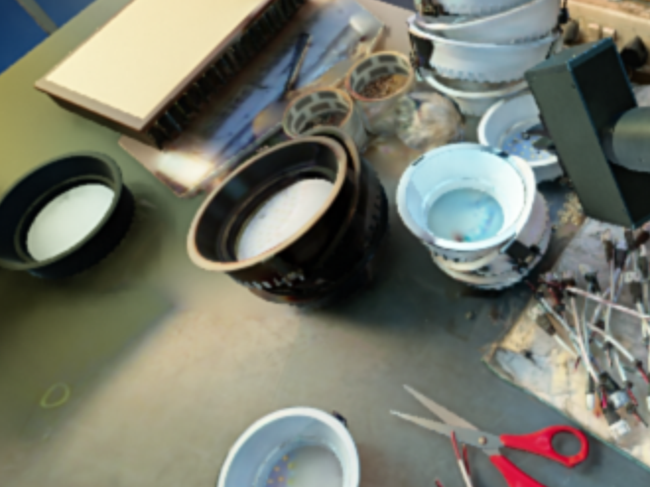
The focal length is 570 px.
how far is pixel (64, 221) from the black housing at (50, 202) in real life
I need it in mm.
Roughly 48 millimeters.
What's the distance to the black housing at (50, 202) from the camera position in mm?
840 millimeters or so.
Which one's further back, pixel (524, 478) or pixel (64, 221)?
pixel (64, 221)
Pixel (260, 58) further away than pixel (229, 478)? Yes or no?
yes
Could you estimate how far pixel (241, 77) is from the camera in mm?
The depth is 871 millimeters.
